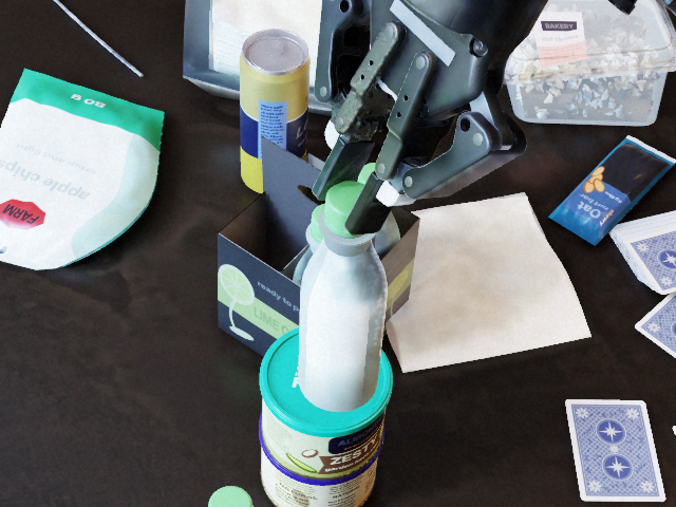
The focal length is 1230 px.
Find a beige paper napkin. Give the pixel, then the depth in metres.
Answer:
(488, 275), 1.021 metres

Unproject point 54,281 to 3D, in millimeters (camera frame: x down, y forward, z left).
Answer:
(23, 1005, 232)

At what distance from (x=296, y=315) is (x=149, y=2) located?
0.485 m

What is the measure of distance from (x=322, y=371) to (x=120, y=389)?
0.281 m

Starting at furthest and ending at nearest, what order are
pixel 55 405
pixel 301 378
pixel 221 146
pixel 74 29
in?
pixel 74 29 > pixel 221 146 > pixel 55 405 > pixel 301 378

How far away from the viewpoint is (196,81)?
1.112 metres

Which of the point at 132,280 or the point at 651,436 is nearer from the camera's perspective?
the point at 651,436

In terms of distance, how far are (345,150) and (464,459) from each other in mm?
371

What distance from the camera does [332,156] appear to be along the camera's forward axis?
62.3cm

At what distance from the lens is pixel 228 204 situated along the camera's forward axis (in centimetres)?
107.0

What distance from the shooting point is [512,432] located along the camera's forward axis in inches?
36.74

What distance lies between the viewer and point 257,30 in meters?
1.088

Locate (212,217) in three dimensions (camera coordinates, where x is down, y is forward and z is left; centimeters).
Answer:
(-3.1, 106.0, 10.8)

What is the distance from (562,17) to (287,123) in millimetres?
305

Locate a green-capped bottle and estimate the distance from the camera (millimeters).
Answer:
[331,284], 659 millimeters

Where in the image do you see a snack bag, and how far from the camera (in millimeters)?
[87,186], 1040 millimeters

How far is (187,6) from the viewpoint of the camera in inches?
46.71

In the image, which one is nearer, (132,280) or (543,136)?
(132,280)

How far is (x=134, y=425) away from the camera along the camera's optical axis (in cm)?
92.0

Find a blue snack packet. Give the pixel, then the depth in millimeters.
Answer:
[585, 213], 1068 millimeters

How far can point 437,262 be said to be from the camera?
3.355ft
